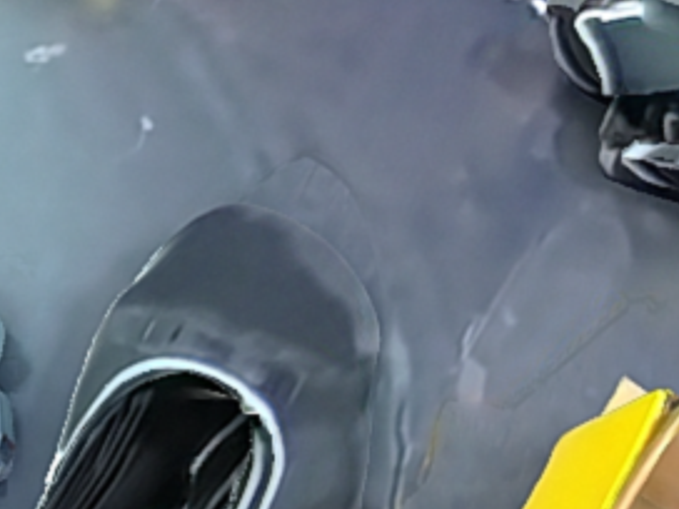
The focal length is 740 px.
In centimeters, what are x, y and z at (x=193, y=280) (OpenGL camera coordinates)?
(-7.8, -1.2, -40.9)

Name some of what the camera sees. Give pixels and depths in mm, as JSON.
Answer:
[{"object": "dark shoe", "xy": [672, 26], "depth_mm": 532}]

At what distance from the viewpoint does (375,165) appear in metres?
0.533

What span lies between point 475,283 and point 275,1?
27.7 cm

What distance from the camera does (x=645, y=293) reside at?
20.18 inches

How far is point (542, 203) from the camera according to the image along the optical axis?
1.741ft

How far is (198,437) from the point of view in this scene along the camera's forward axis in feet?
1.362

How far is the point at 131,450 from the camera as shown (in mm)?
378

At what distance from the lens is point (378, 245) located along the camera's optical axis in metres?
0.506

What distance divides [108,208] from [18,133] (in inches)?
3.28

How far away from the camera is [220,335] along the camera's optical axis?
1.325 ft

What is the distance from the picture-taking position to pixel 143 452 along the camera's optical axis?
0.384 m

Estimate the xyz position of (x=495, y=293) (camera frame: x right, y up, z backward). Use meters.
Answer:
(0.106, -0.024, -0.498)
